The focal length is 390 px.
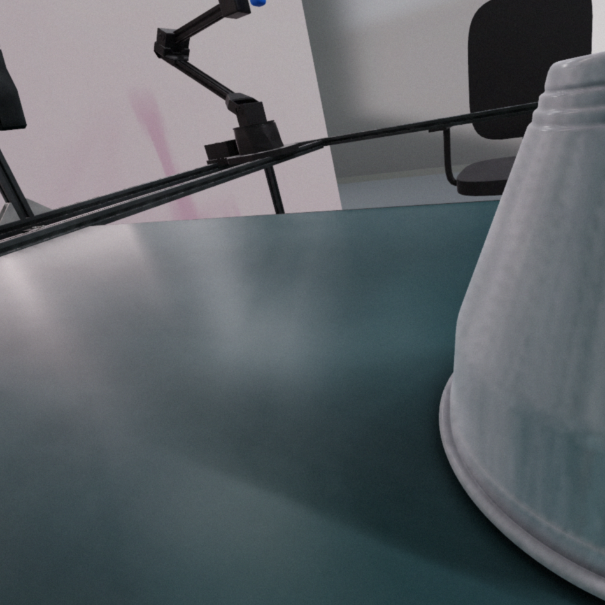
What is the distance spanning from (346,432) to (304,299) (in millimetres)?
90

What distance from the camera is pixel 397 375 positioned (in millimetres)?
123

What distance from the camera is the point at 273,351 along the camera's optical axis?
0.155 metres

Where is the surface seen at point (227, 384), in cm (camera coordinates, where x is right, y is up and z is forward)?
(-2.6, -2.8, 14.3)

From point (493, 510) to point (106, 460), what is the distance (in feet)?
0.349

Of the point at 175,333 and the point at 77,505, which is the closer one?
the point at 77,505

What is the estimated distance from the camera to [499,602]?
0.066 meters

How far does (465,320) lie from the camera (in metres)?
0.080

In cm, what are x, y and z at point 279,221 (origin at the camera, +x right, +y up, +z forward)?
(-1.9, 7.3, 34.4)

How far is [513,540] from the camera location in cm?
7.0

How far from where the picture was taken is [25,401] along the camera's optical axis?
6.59 inches

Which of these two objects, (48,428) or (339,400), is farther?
(48,428)

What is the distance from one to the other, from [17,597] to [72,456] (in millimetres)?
41

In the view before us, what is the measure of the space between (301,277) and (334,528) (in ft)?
0.474

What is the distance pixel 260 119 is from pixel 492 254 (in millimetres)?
928

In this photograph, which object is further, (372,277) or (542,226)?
(372,277)

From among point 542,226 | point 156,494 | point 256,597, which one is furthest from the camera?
point 156,494

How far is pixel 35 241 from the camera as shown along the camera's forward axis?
20.26 inches

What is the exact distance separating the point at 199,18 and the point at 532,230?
39.58 inches

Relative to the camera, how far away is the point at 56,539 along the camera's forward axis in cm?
10.4

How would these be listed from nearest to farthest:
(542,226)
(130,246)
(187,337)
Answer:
(542,226) < (187,337) < (130,246)

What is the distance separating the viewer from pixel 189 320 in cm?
19.9

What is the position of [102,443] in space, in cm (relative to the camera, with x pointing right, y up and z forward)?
(-6.1, -4.3, 13.2)
